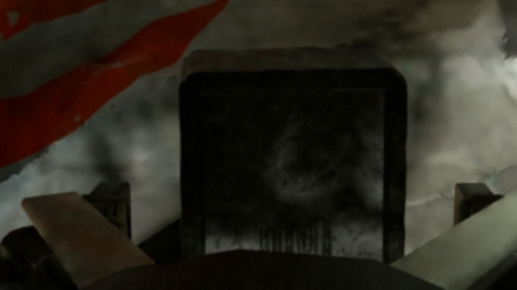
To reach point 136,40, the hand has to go left.
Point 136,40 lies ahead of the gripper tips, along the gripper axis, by 3.2 centimeters.
